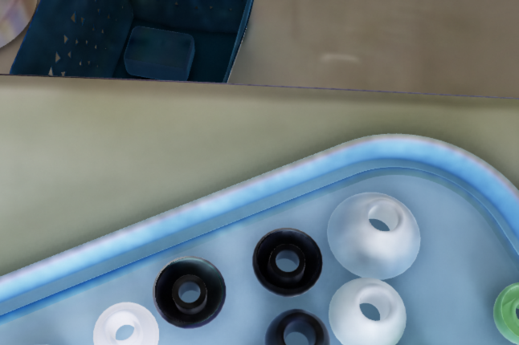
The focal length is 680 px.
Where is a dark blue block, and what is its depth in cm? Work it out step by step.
Pixel: (157, 49)
Endpoints: (126, 49), (192, 60)
Span in the image = √((192 − 126)² + (60 − 49)²) = 67 px
Physical span ≈ 10.3 cm
Distance from the camera = focal length × physical span ÷ span in the image = 680 × 10.3 ÷ 67 = 104.5 cm
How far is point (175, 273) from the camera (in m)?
0.134
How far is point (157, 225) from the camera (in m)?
0.141
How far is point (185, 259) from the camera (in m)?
0.131
